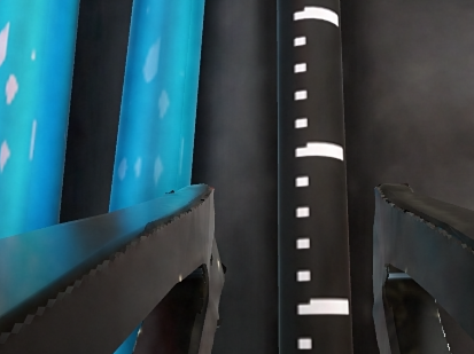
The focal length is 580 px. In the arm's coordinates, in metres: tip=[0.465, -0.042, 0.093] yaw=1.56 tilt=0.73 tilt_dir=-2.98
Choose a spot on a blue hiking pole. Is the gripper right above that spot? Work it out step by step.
Blue hiking pole: pixel (13, 61)
Where the gripper would land: (303, 235)
Gap right in the image ≈ -0.053 m
Gap up in the image ≈ 0.032 m
Image right, in the arm's axes = (cos(yaw), sin(yaw)) = (cos(1.56), sin(1.56)) = (0.011, 1.000)
Image up, in the arm's axes = (-sin(yaw), cos(yaw)) = (-1.000, 0.011)
Move = gap right · image right + gap up · image up = -0.053 · (0.011, 1.000) + 0.032 · (-1.000, 0.011) = (-0.033, -0.053) m
Goal = tip + move = (0.465, -0.042) + (-0.033, -0.053) = (0.432, -0.095) m
Distance to move = √((-0.033)² + (-0.053)²) = 0.062 m
Lined up (within 0.02 m)? 0.062 ≥ 0.02, so no
